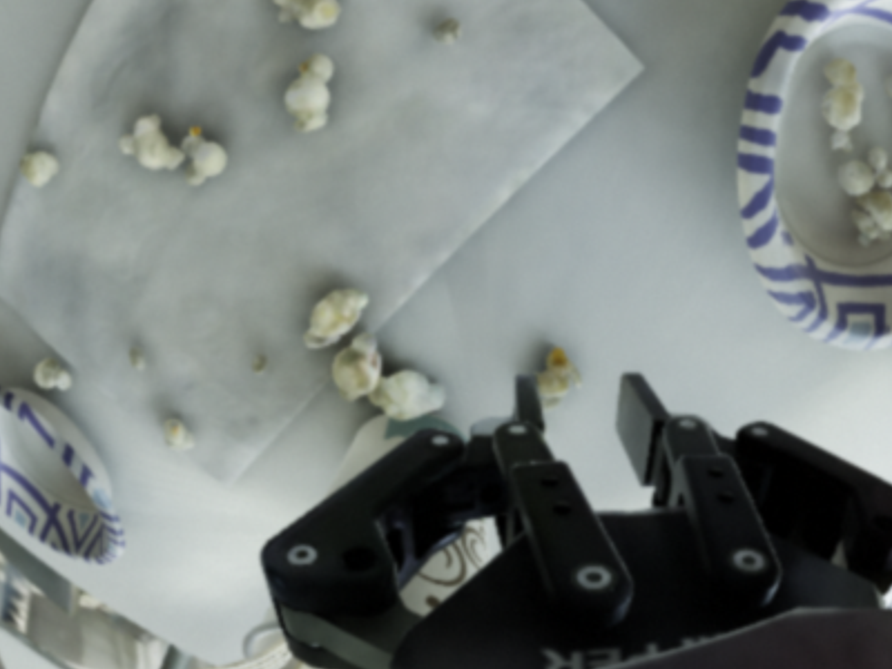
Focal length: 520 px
the empty blue patterned bowl at (47, 451) forward separation from the jaw tips along the gripper's pointing direction: 2.3 inches
the empty blue patterned bowl at (47, 451) in-plane end effector correction: 12.6 inches to the left, 3.3 inches down
wrist cam up-down from the gripper axis to pixel (346, 121): 3.6 inches up
